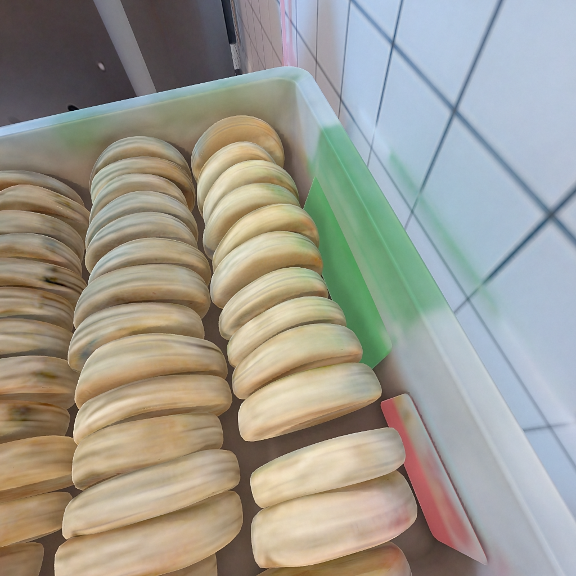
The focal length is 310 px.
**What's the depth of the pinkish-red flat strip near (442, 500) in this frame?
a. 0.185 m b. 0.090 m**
a

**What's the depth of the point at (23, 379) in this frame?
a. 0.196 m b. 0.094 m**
a

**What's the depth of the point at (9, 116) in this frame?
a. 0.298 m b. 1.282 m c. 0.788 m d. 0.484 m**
c

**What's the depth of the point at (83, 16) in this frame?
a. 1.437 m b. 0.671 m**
b

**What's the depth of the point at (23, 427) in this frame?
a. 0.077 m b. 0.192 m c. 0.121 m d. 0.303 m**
b

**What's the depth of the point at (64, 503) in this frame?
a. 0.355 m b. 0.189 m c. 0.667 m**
b

